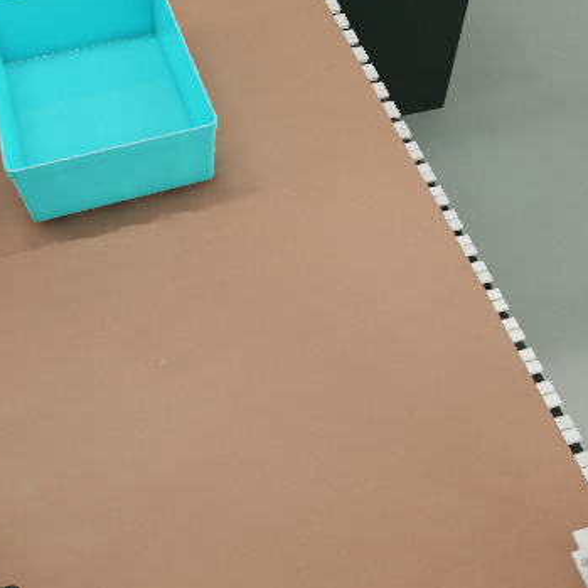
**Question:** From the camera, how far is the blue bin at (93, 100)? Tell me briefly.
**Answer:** The blue bin at (93, 100) sits 104.7 cm from the camera.

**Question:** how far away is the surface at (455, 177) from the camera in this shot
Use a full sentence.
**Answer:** Judging by eye, the surface at (455, 177) is 198.2 cm from the camera.

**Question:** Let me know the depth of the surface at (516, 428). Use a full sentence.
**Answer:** The surface at (516, 428) has a depth from the camera of 80.8 cm.

